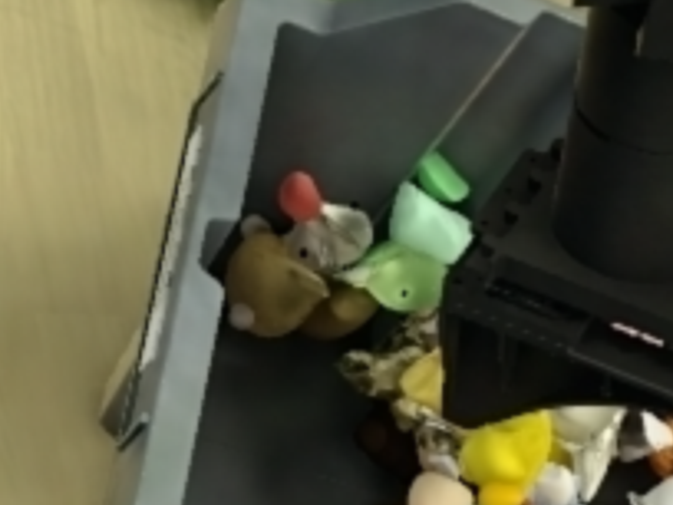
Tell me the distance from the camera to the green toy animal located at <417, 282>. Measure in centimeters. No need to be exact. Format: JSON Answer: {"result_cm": 123}
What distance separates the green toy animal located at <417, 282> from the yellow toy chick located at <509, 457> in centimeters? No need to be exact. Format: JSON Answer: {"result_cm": 16}
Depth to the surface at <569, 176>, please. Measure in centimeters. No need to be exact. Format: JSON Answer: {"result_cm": 101}
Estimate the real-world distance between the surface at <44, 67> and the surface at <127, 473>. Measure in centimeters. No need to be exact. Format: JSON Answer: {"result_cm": 27}
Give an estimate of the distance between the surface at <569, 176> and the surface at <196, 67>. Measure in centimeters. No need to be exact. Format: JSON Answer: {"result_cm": 34}
